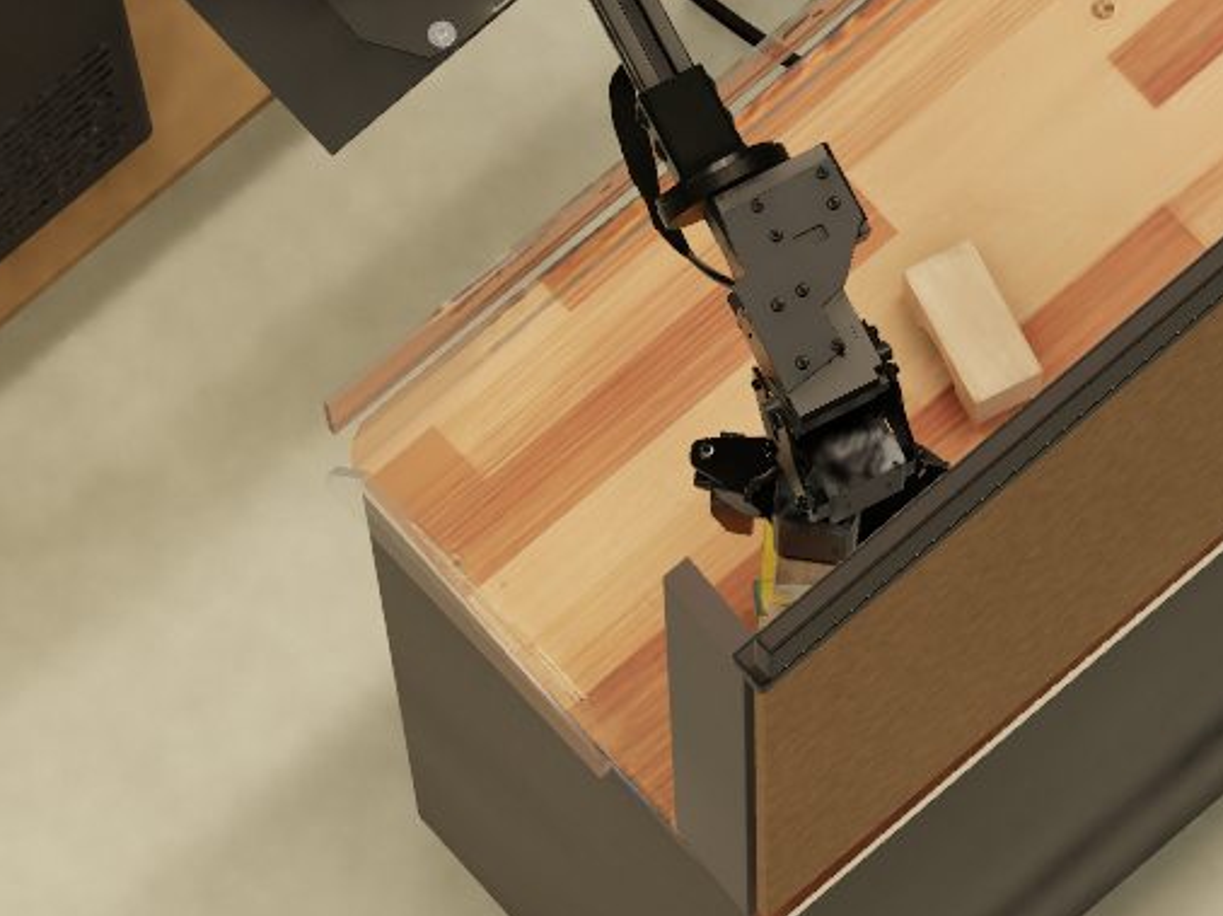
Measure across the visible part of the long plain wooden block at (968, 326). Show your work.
Physical size: about 6.5 cm
Edges: (930, 256), (1012, 405)
Size in the image = sqrt((1012 - 930)^2 + (405 - 256)^2) = 170 px
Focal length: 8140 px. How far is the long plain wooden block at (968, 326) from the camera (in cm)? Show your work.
Depth = focal length * physical size / size in the image = 8140 * 6.5 / 170 = 311.2 cm
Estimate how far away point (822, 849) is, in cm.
306.1
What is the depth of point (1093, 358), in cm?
272.8
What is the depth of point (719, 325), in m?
3.159
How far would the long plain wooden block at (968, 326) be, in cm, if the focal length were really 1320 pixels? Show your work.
Depth = focal length * physical size / size in the image = 1320 * 6.5 / 170 = 50.5 cm
